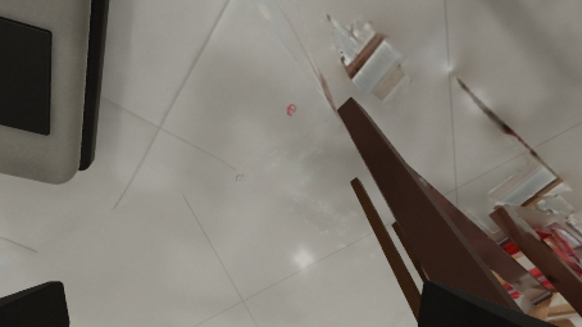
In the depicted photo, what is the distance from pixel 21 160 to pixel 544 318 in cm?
172.8

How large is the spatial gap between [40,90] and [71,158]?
0.518 feet

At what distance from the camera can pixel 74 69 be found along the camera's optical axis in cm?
58.3

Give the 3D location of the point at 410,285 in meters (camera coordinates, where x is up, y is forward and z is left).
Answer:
(-0.228, 0.683, -0.219)

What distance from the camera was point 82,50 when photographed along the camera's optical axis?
582 millimetres

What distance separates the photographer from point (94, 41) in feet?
2.064

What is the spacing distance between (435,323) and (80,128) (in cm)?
75.3

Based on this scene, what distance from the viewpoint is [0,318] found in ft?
0.198

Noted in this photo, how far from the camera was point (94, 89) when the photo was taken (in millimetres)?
681

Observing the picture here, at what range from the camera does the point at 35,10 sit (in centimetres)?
51.1

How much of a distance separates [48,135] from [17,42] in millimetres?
171

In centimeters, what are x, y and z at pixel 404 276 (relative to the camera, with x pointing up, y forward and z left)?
(-21.8, 70.3, -21.4)

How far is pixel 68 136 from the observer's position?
640mm

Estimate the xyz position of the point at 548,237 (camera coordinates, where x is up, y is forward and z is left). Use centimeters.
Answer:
(-22.3, 114.4, -76.8)

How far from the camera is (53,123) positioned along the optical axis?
0.610m

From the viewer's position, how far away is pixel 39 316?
0.235 ft

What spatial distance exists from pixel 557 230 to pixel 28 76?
4.835ft
